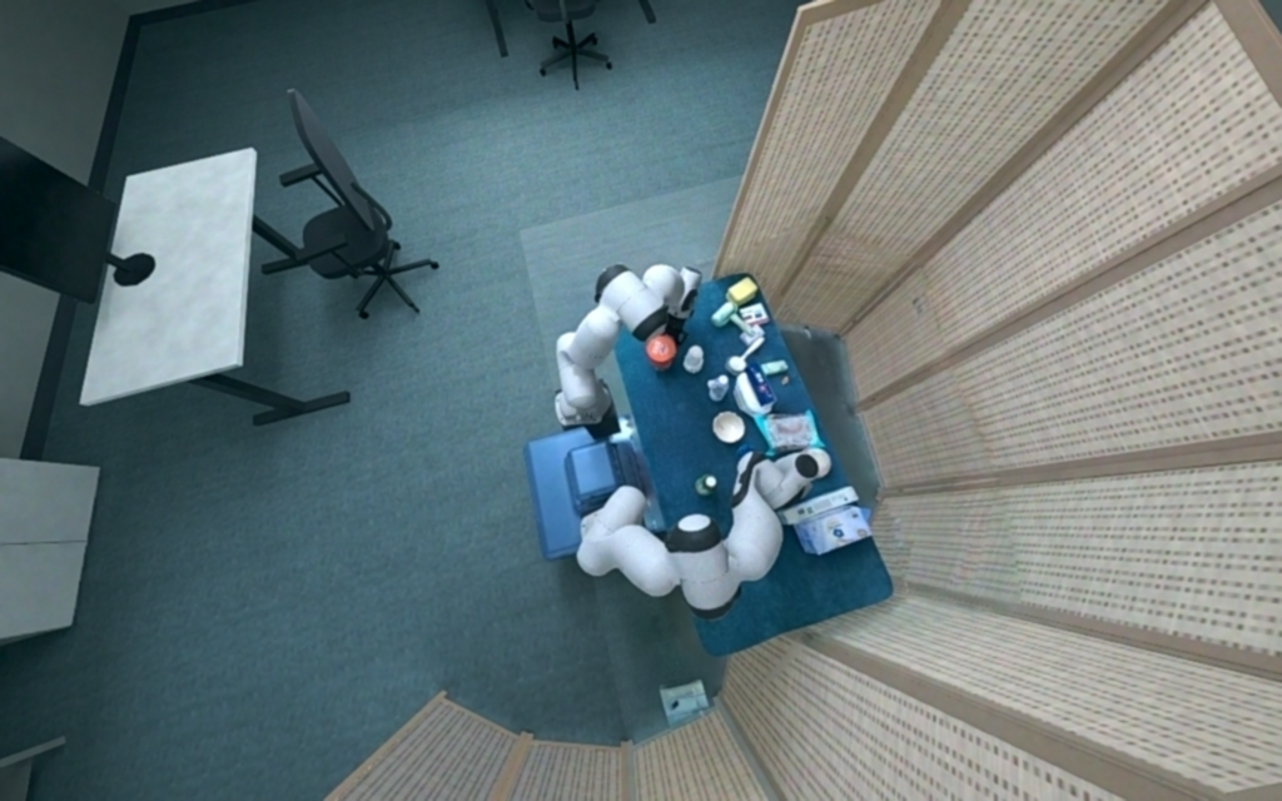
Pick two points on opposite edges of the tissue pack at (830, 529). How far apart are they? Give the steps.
Physical span ≈ 24.0 cm
Endpoints: (800, 541), (868, 516)
Span in the image = √((868 - 800)² + (541 - 516)²) = 72 px
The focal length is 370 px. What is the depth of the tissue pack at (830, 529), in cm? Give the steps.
Distance from the camera = focal length × physical span / span in the image = 370 × 24.0 / 72 = 123.3 cm
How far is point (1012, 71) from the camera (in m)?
1.027
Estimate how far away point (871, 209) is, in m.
1.515
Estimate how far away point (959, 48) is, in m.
1.001
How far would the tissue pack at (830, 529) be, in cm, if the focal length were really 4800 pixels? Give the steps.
Distance from the camera = focal length × physical span / span in the image = 4800 × 24.0 / 72 = 1600.0 cm
